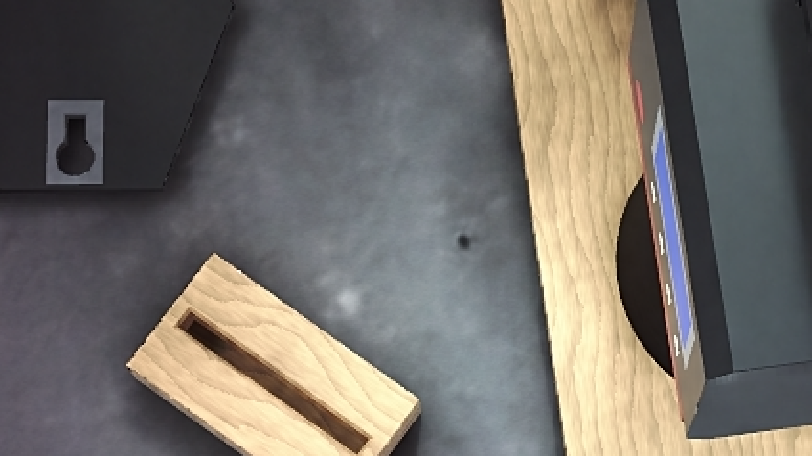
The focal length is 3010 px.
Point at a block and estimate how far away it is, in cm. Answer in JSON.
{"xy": [320, 405], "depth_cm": 84.6}
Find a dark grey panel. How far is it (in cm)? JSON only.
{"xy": [83, 52], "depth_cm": 87.4}
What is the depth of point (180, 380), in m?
0.84
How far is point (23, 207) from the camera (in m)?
0.87
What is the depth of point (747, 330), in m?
0.67
